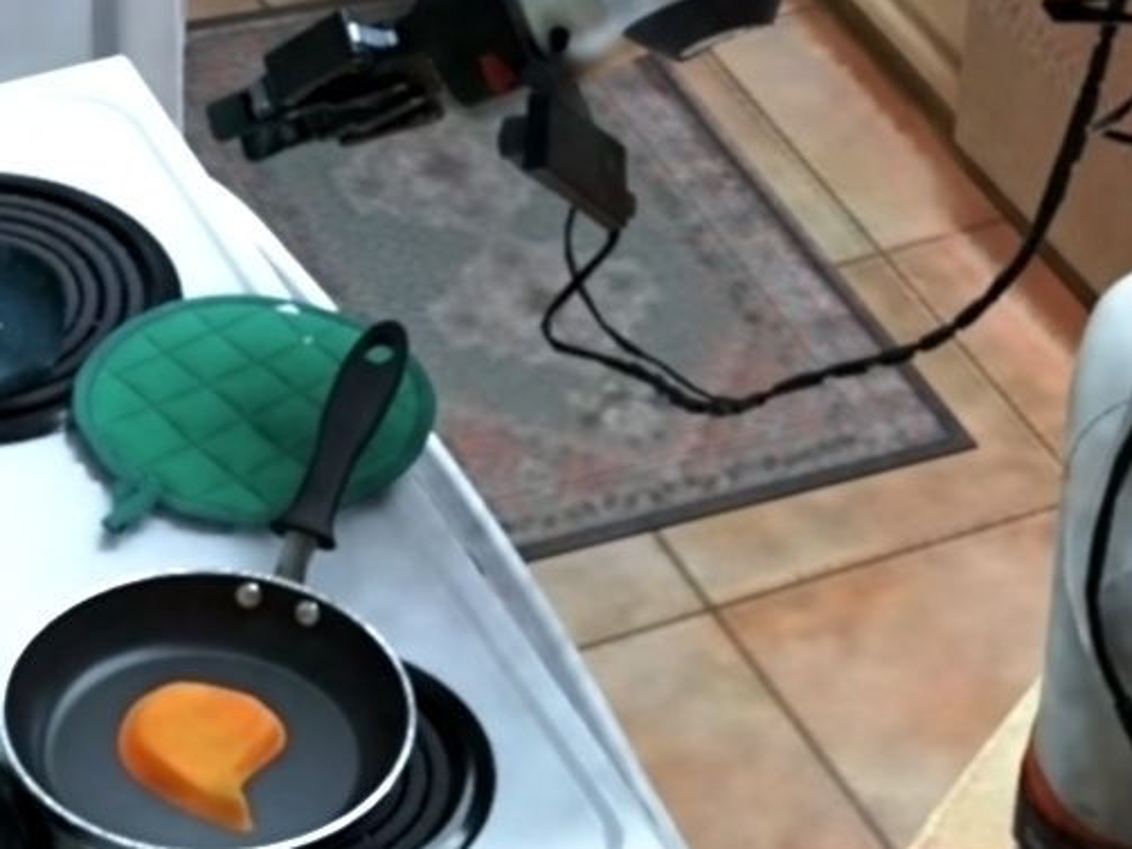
To grasp the orange blob, what opening width is needed?
=> 0.07 metres
In this picture, how far from the camera is the black pan seen at (320, 766)?
=> 2.31 metres
